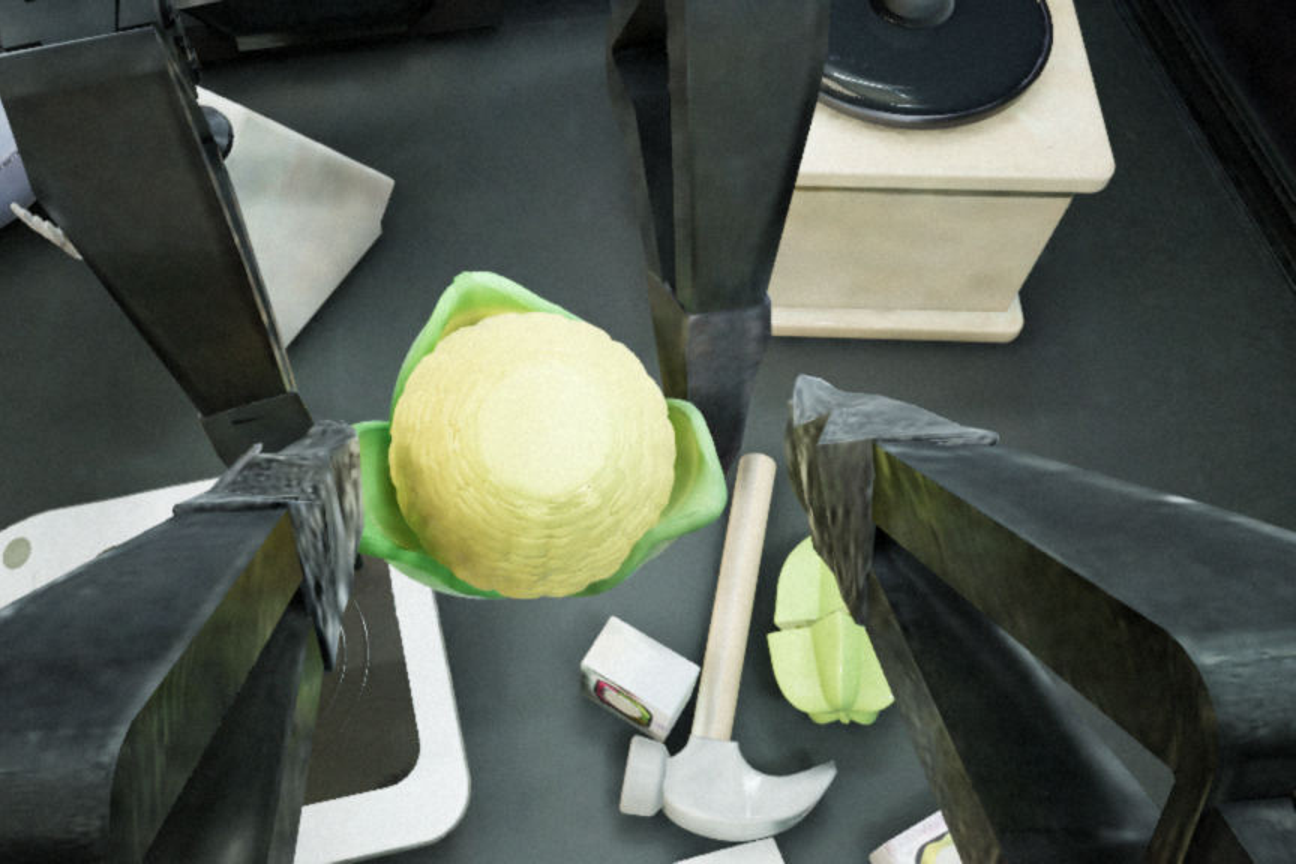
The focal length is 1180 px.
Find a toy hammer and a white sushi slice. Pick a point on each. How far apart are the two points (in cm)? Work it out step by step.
Toy hammer: at (695, 777), depth ≈ 41.5 cm
White sushi slice: at (639, 687), depth ≈ 42.0 cm
Gap across the image ≈ 3.6 cm
Depth gap = 42.0 - 41.5 = 0.5 cm
Total distance = √(gap across the image² + depth gap²) = √(3.6² + 0.5²) = 3.6 cm
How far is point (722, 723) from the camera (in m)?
0.431
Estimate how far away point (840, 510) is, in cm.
13.0
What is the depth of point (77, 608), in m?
0.095
